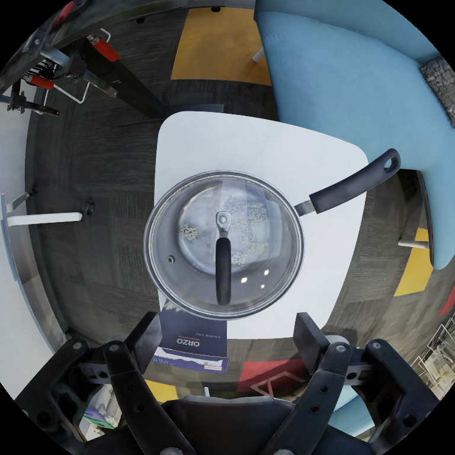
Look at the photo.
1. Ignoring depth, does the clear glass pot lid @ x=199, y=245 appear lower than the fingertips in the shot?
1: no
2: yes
1
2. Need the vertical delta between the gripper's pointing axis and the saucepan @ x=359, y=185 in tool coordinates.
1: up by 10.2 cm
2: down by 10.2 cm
1
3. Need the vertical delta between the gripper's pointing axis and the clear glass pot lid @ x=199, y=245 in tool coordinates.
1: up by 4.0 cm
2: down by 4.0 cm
1
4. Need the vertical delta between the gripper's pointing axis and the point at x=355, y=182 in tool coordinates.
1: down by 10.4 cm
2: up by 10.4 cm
2
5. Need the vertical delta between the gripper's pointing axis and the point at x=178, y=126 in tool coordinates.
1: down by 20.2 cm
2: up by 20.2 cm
2
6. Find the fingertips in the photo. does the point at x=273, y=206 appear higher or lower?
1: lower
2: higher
2
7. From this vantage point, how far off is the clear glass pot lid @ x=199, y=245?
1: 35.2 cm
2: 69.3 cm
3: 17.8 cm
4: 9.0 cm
3
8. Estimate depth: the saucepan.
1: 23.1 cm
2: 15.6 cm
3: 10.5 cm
2
